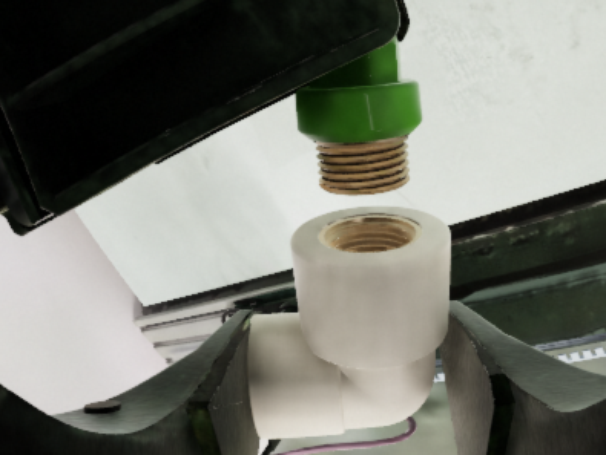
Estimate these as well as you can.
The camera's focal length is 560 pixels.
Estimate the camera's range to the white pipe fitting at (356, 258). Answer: 113 mm.
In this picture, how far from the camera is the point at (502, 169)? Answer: 380 mm.
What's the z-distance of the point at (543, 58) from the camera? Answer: 322 mm.
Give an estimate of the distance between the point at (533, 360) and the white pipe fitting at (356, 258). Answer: 41 mm.
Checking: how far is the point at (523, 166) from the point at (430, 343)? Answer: 289 mm.
